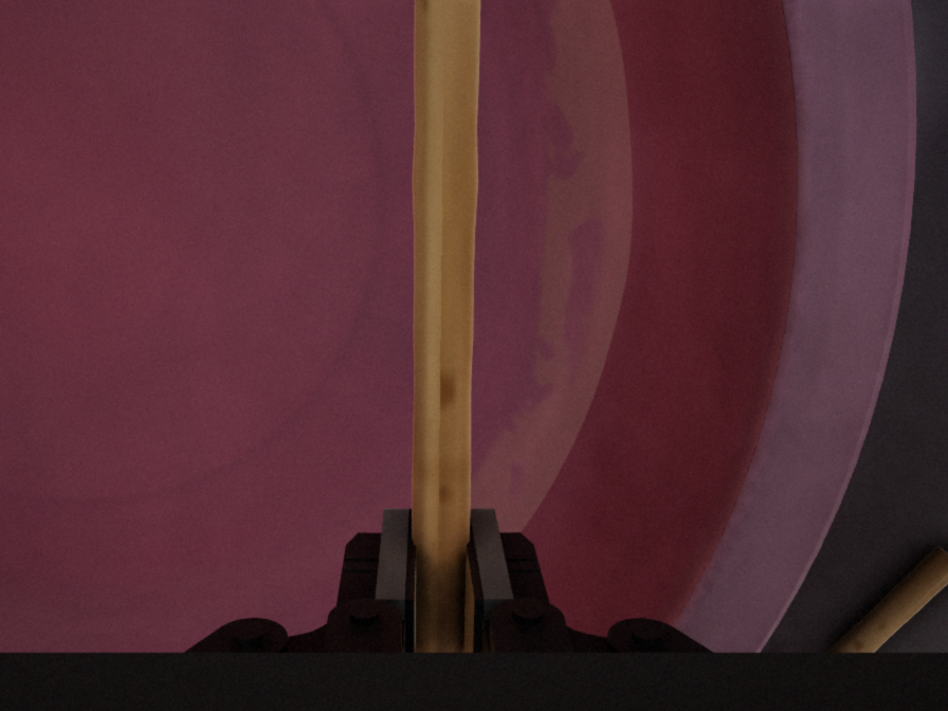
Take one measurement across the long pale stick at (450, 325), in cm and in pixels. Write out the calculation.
Physical size ≈ 1.0 cm
Edge pixels: (413, 325), (472, 326)
Size in the image = √((472 - 413)² + (326 - 325)²) = 59 px
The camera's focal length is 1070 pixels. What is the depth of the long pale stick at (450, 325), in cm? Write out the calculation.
Distance from the camera = focal length · physical size / size in the image = 1070 · 1.0 / 59 = 18.1 cm
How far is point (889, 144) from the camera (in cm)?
23.9
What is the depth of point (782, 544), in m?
0.276
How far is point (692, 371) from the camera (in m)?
0.295
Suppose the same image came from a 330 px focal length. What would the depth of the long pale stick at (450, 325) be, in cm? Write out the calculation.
Distance from the camera = focal length · physical size / size in the image = 330 · 1.0 / 59 = 5.6 cm
